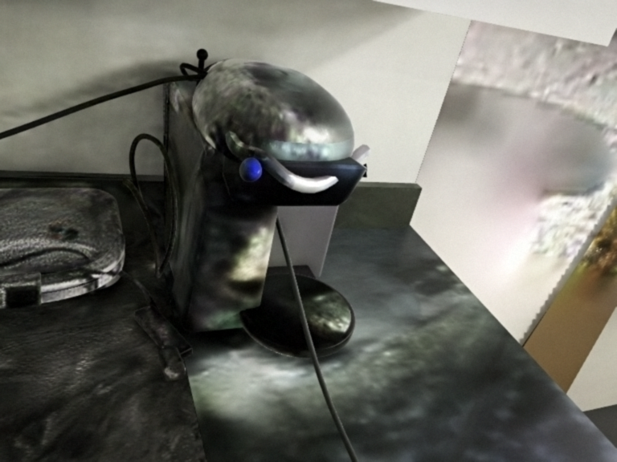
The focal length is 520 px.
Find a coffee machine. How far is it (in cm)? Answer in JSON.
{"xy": [232, 237], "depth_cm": 64.2}
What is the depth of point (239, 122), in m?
0.608
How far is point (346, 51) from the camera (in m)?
0.871
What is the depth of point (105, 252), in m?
0.702
